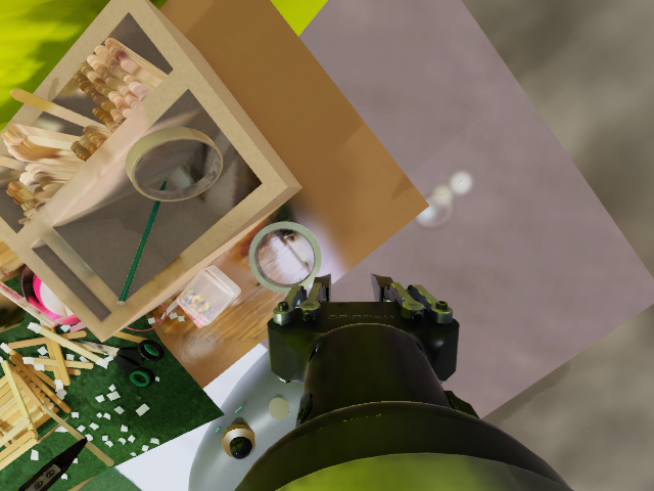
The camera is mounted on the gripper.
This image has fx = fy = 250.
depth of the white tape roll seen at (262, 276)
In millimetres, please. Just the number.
331
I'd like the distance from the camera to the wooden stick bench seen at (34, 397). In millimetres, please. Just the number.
372
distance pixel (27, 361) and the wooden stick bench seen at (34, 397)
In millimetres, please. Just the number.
55
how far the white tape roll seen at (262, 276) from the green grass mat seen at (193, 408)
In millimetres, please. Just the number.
242
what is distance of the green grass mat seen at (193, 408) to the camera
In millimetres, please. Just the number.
378
